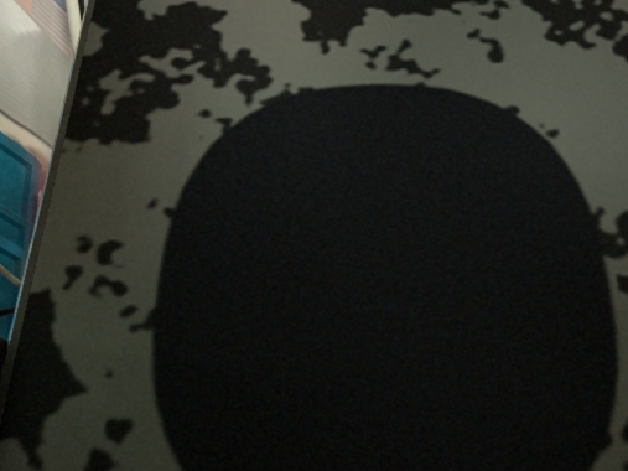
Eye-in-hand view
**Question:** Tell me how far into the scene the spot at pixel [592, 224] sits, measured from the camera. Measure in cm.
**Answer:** 8.5

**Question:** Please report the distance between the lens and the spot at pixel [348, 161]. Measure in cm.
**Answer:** 9.1

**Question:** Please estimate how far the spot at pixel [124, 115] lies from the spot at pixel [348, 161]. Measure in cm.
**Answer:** 2.6

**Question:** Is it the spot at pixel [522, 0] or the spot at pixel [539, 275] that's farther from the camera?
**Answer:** spot at pixel [522, 0]

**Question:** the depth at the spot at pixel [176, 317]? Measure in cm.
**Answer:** 8.2

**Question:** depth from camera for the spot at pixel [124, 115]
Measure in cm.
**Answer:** 9.6

